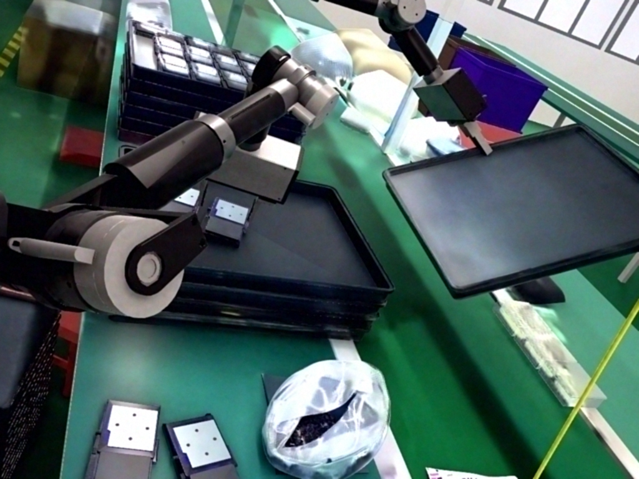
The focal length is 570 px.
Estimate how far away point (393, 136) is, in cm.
176.8
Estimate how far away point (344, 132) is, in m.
1.858
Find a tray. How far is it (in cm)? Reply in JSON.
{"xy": [151, 90], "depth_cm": 118.3}
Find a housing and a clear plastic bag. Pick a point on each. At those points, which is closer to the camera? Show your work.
Housing: pixel (193, 450), depth: about 63.8 cm
Clear plastic bag: pixel (362, 398), depth: about 72.0 cm
Depths: 63.8 < 72.0
Closer to the camera: housing
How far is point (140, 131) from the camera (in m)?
1.228
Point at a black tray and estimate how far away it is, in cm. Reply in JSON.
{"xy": [521, 217], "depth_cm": 94.0}
